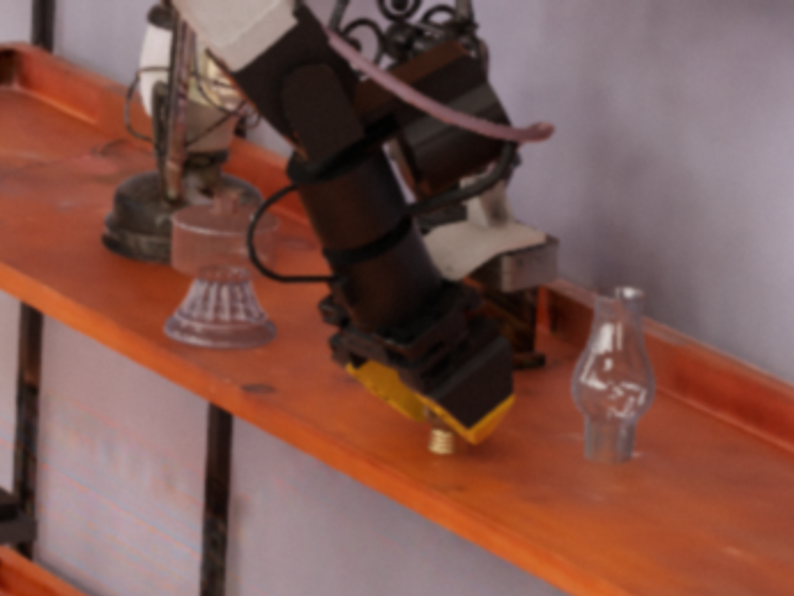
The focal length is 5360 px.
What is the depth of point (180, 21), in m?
3.480
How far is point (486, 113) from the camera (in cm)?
305.9
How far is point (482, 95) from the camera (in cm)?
306.0
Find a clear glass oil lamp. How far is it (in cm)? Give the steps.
Position in the image: (217, 238)
Endpoints: (219, 193), (219, 349)
Size in pixels = 349 - 193 = 156 px
Physical size ≈ 9.8 cm
Depth = focal length × physical size / size in pixels = 5360 × 9.8 / 156 = 336.7 cm
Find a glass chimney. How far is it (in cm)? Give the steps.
Position in the image: (611, 424)
Endpoints: (613, 285), (613, 464)
Size in pixels = 464 - 285 = 179 px
Physical size ≈ 10.6 cm
Depth = focal length × physical size / size in pixels = 5360 × 10.6 / 179 = 317.4 cm
